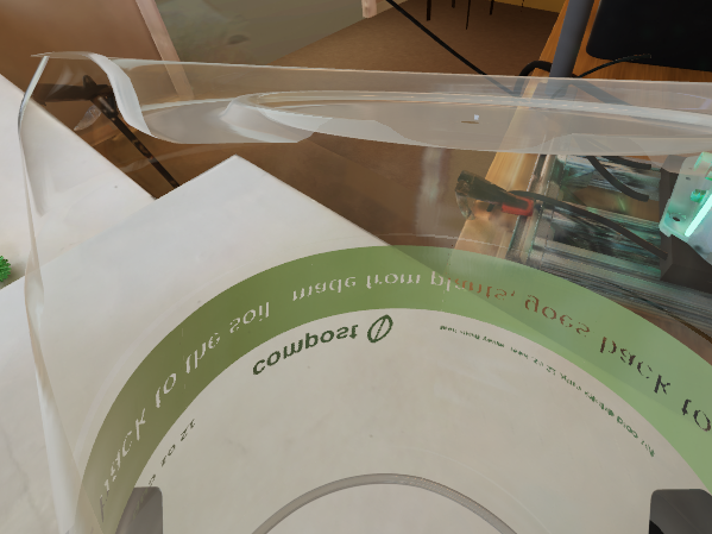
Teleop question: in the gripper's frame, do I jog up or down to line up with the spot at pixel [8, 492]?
Down.
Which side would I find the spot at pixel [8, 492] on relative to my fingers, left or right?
Left.
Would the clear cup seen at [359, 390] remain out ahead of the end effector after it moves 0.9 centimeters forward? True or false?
True.
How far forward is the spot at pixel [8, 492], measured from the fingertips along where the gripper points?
8.0 centimeters.
